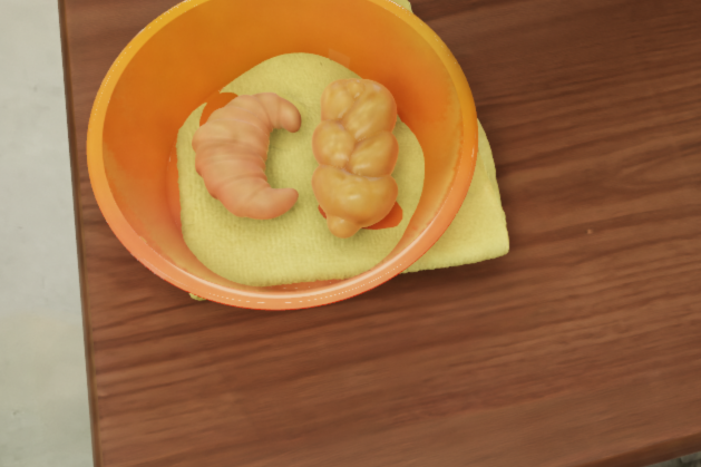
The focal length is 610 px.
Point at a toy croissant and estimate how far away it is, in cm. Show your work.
Pixel: (246, 124)
Edge pixels: (242, 217), (248, 94)
Apparent span = sqrt((248 - 242)^2 + (217 - 94)^2) = 123 px
True span ≈ 5.9 cm
Depth = focal length * true span / apparent span = 610 * 5.9 / 123 = 29.3 cm
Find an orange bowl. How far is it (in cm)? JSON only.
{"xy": [205, 50], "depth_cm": 29.2}
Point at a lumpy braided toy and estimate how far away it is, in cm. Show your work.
Pixel: (347, 123)
Edge pixels: (354, 78), (354, 233)
Apparent span = 233 - 78 = 155 px
True span ≈ 7.3 cm
Depth = focal length * true span / apparent span = 610 * 7.3 / 155 = 28.7 cm
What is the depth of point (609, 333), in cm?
28.3
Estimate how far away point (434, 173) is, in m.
0.284
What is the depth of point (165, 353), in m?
0.271
